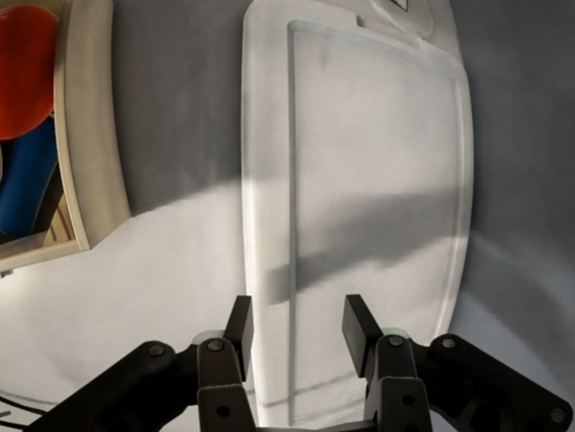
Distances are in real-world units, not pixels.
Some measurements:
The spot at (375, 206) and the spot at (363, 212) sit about 10 millimetres from each other.
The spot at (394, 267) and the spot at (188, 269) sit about 136 millimetres from each other.
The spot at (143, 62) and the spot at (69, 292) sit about 141 millimetres from each other.
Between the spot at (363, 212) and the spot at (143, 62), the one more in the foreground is the spot at (143, 62).
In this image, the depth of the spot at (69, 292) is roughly 109 millimetres.
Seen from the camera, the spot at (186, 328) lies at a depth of 137 millimetres.
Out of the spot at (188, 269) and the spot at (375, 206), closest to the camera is the spot at (188, 269).
